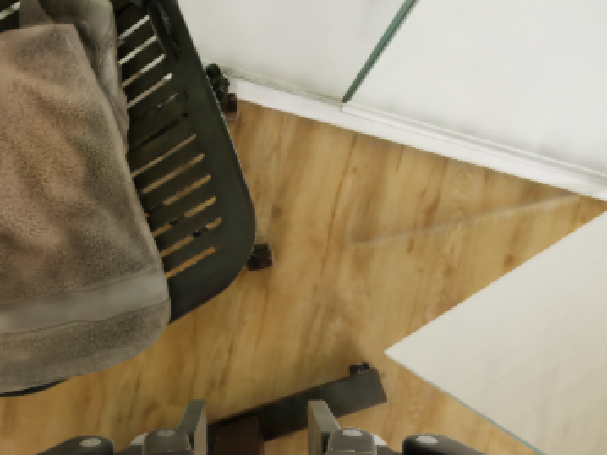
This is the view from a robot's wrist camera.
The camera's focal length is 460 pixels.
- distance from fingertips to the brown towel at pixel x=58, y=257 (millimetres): 411
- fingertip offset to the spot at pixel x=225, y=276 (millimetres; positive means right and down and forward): (-35, -53, 357)
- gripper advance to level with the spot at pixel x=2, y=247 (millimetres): 326
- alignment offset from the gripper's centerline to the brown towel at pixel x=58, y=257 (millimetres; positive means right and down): (-221, -73)
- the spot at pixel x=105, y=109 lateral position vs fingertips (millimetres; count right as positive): -167
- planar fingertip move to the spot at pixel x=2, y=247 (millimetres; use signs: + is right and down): (-276, -84)
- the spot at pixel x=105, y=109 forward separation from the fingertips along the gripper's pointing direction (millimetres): 324
